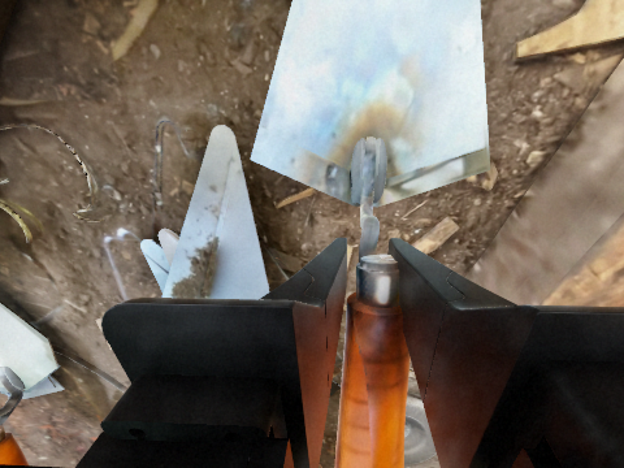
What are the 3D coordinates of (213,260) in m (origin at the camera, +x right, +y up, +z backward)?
(-0.069, -0.019, -0.197)

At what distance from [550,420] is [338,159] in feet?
0.430

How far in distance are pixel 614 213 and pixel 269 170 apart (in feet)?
0.665

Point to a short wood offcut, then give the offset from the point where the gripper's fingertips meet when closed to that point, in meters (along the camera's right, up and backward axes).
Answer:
(440, 238), offset (0.076, 0.003, -0.079)

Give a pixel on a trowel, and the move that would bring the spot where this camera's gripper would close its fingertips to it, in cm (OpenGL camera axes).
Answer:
(358, 77), offset (0.1, 8.5, -2.0)

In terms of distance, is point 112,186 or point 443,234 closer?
point 443,234

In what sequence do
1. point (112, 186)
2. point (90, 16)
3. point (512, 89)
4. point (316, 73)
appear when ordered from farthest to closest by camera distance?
point (112, 186)
point (90, 16)
point (512, 89)
point (316, 73)

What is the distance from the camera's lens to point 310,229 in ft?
0.686

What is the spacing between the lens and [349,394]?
0.089 metres

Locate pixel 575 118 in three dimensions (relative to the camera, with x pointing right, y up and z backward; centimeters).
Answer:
(17.8, 7.8, -15.6)

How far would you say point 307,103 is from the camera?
0.136 meters

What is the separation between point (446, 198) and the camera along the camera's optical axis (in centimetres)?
18.8

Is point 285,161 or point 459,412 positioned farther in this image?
point 285,161

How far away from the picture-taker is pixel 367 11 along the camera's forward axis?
0.386 ft

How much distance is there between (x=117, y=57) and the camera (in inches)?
7.38

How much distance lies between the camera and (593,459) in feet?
0.086

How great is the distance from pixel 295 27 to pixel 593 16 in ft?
0.564

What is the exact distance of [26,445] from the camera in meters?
0.406

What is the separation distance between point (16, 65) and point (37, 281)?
0.186 meters
